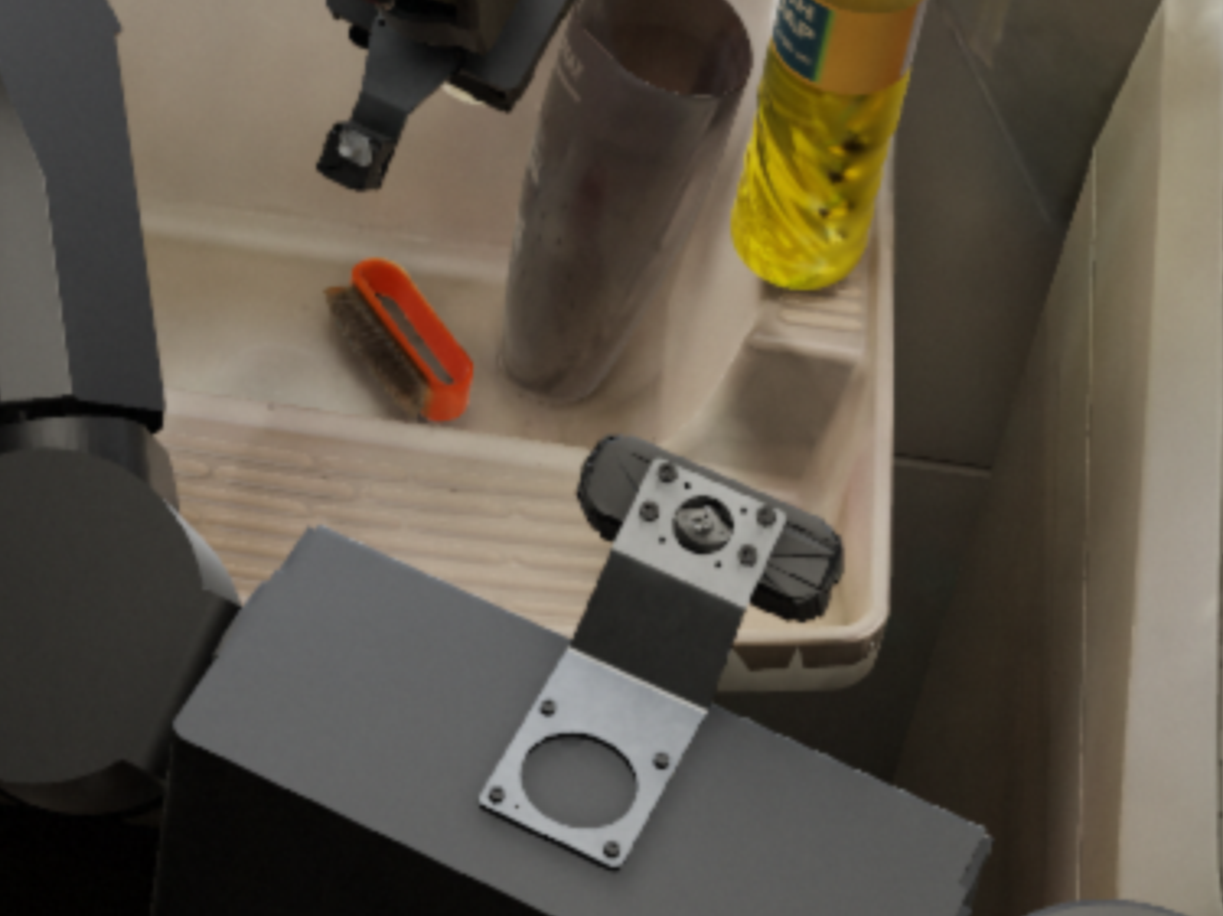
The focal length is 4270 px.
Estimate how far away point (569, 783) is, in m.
1.449
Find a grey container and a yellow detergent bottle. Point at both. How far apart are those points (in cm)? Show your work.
Grey container: pixel (601, 158), depth: about 214.3 cm
Yellow detergent bottle: pixel (839, 50), depth: about 186.0 cm
Offset across the image: about 8.6 cm
Depth offset = 214.3 - 186.0 = 28.3 cm
Total distance = sqrt(offset across the image^2 + depth offset^2) = sqrt(8.6^2 + 28.3^2) = 29.6 cm
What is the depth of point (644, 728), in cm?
146.4
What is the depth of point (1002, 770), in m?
2.073
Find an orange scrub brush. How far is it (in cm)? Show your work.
Location: (373, 324)
Edge pixels: (352, 274), (458, 417)
Span in pixels = sqrt((458 - 352)^2 + (417 - 274)^2) = 178 px
Physical span: about 9.7 cm
Depth = focal length * physical span / span in pixels = 4270 * 9.7 / 178 = 232.7 cm
